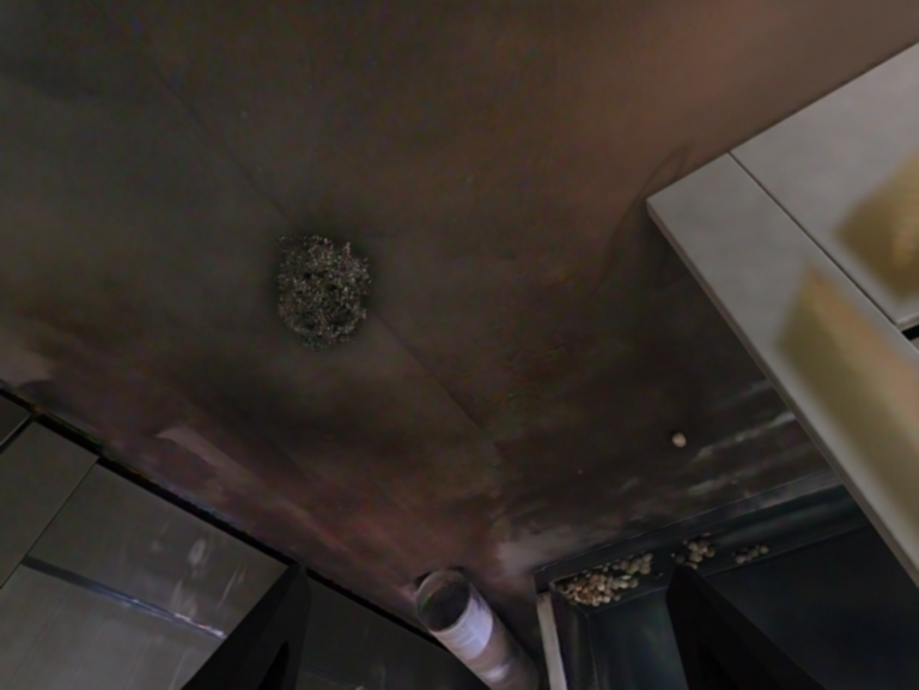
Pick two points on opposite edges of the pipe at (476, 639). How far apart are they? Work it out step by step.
True size ≈ 6.3 cm
Opposite edges: (456, 656), (500, 620)
Size in pixels = √((500 − 456)² + (656 − 620)²) = 57 px
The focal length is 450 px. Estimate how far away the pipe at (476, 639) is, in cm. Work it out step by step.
Distance from the camera = focal length × true size / size in pixels = 450 × 6.3 / 57 = 49.7 cm
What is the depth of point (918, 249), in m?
0.175
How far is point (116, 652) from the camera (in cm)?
30.7
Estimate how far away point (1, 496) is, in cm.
27.7
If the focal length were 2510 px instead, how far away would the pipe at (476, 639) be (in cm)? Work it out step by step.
Distance from the camera = focal length × true size / size in pixels = 2510 × 6.3 / 57 = 277.4 cm
